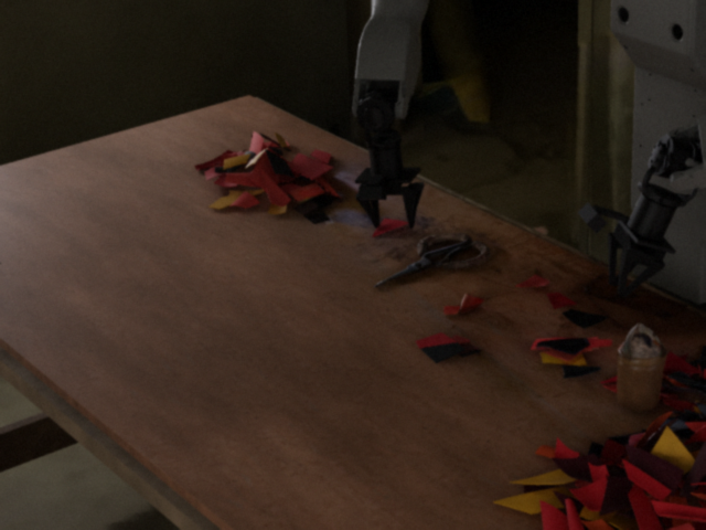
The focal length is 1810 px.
the depth at the black triangle near (x=576, y=343)?
(A) 4.6 metres
(B) 2.8 metres
B
Please compute the straight-line distance between the scissors near (x=425, y=262) and the black triangle near (x=576, y=343).
(A) 0.2 metres
(B) 0.4 metres
B
How much further away from here is the scissors near (x=425, y=262) than the tan cylinder near (x=641, y=392)?
(A) 0.5 metres
(B) 0.8 metres
(C) 1.2 metres
(D) 2.0 metres
A
